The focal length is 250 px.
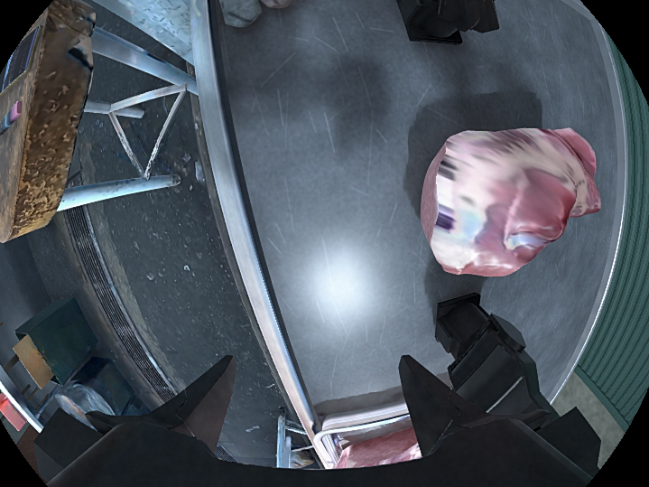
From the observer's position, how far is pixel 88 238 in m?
1.02

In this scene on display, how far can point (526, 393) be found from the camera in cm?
13.3

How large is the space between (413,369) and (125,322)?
5.873 feet

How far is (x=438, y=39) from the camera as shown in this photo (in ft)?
0.59

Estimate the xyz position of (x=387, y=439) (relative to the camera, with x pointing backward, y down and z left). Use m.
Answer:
(-0.379, 0.391, -0.130)

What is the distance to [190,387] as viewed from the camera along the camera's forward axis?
82 mm

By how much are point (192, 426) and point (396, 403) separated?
1.255 ft

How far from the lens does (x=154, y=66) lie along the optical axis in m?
0.44

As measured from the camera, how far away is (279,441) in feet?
3.89

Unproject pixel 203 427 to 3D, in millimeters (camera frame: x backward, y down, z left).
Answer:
(-73, 75, 49)

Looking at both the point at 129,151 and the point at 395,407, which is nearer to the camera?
the point at 395,407

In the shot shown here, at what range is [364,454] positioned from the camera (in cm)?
35.7

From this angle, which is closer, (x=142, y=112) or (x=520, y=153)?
(x=520, y=153)

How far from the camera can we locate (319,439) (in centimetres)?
31.5

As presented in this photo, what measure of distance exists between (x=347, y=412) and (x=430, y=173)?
0.38 meters

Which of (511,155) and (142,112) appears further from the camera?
(142,112)

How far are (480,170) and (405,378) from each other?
0.527 ft
